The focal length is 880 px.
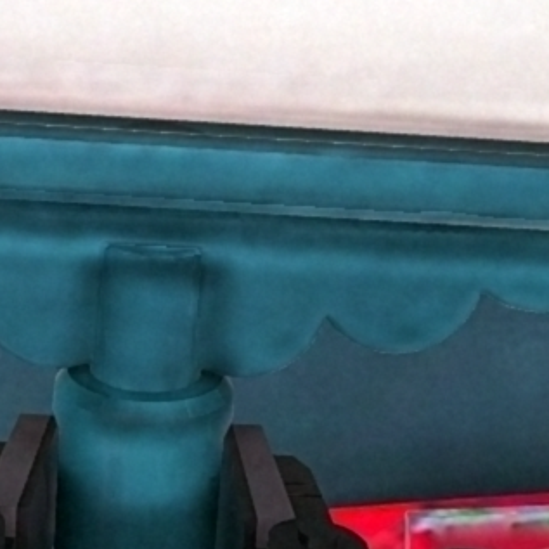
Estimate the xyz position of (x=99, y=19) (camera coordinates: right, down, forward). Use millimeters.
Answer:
(-21, -30, 101)

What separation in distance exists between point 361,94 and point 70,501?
0.07 metres

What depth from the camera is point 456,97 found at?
0.373 feet

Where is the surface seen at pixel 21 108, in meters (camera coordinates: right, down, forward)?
(-0.034, -0.023, 0.116)

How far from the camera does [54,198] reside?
4.38 inches

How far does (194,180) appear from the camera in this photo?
0.11 m

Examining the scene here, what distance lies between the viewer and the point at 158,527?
0.13 meters

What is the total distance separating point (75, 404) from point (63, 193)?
0.03 m

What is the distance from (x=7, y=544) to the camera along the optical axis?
0.11 metres

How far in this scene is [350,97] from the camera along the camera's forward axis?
0.11m

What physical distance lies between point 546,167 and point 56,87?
6.4 centimetres

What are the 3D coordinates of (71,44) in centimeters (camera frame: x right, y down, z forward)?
(-2.4, -2.8, 10.2)

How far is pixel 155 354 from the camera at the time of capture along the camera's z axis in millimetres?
125

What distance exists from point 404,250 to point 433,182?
17 mm

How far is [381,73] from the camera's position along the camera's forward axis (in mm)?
109

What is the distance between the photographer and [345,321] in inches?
5.18

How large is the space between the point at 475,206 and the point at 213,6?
0.139ft

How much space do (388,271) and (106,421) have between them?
0.149 ft
